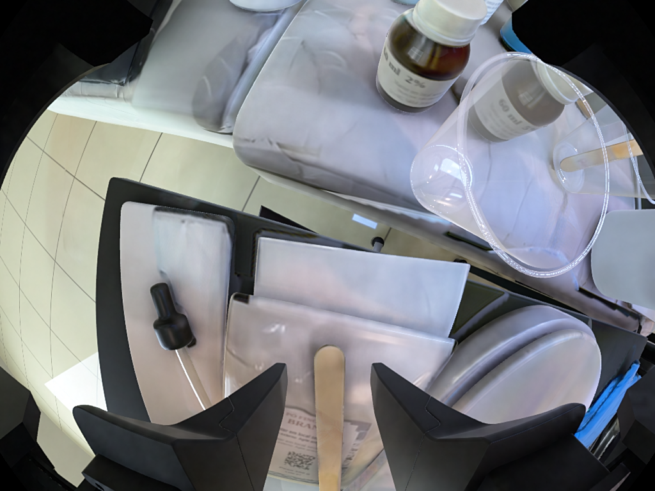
The camera sees the black dropper seen at (x=167, y=321) at a depth of 0.116m.
From the look of it, the wooden stirring stick seen at (x=334, y=367) is 0.110m from the camera.
Looking through the camera, the clear plastic cup seen at (x=489, y=187) is about 0.132m away.
Weighing pixel (x=128, y=80) against pixel (x=110, y=122) for camera distance, the nearer is pixel (x=128, y=80).
Of pixel (x=458, y=309) and pixel (x=285, y=22), the more distant from the viewpoint is pixel (x=285, y=22).
The estimated depth of pixel (x=483, y=396) from the camera is 0.098m.
